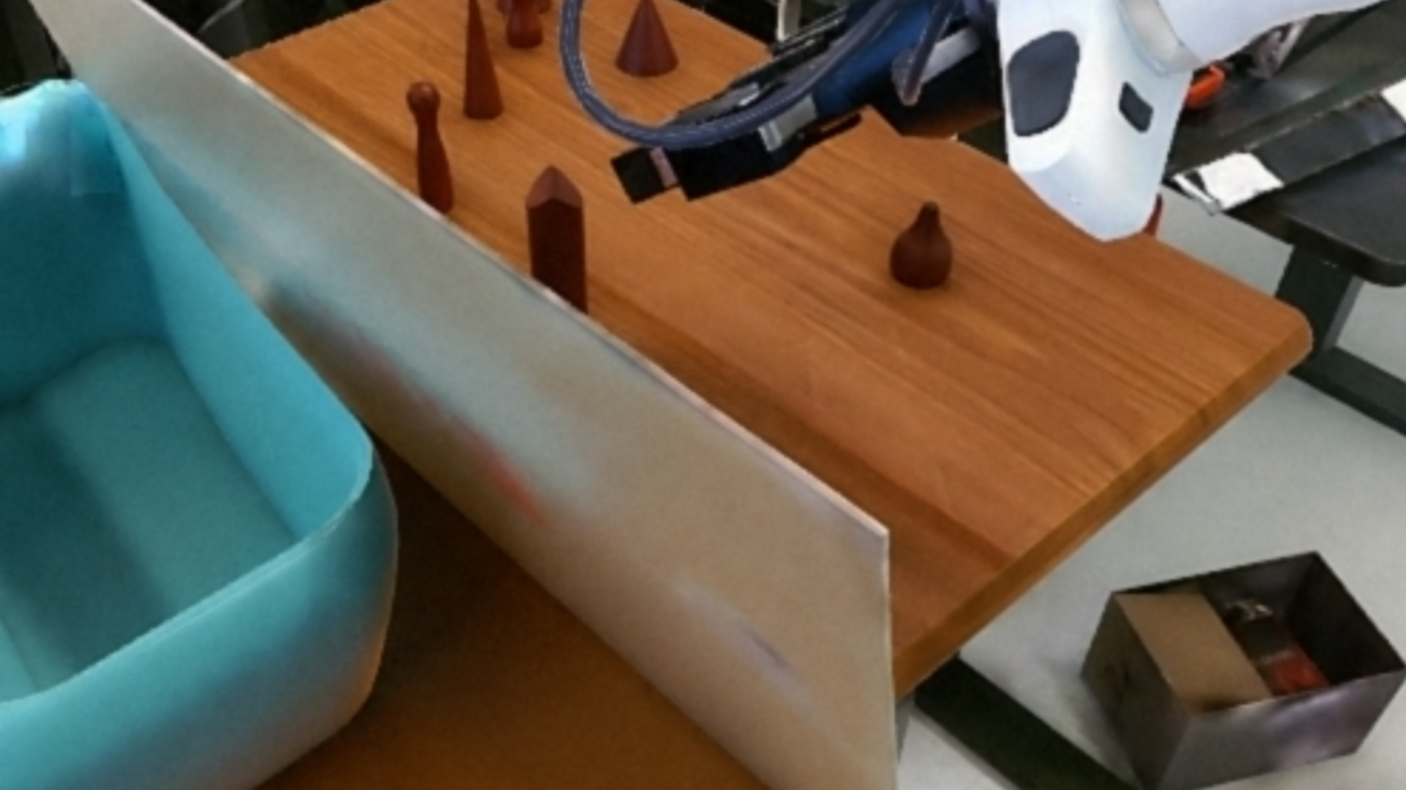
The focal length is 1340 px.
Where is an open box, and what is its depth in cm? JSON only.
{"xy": [1183, 680], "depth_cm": 126.5}
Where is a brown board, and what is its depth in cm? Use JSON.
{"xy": [691, 592], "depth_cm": 50.8}
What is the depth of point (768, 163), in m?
0.47
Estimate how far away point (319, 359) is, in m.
0.78
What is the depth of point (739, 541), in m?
0.43
